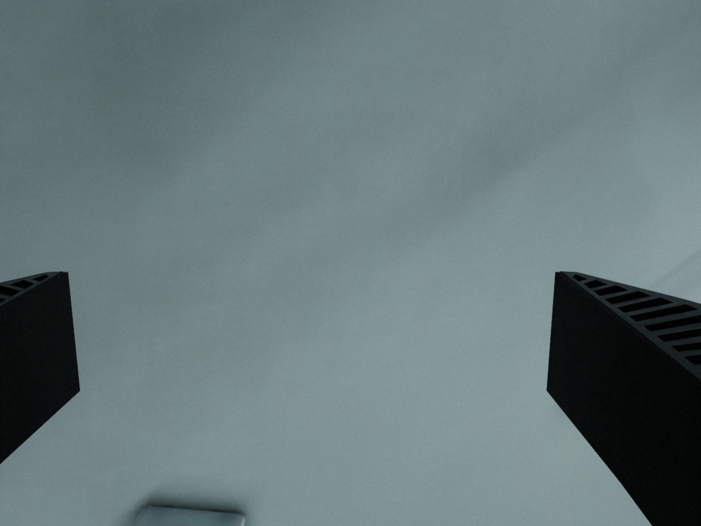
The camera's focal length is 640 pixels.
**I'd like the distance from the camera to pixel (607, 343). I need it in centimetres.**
10.8

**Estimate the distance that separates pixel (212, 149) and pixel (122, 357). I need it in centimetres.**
9.2

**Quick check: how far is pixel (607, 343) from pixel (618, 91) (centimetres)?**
14.0

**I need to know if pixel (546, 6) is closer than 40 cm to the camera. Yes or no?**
Yes.

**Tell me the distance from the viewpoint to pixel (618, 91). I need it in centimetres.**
21.8

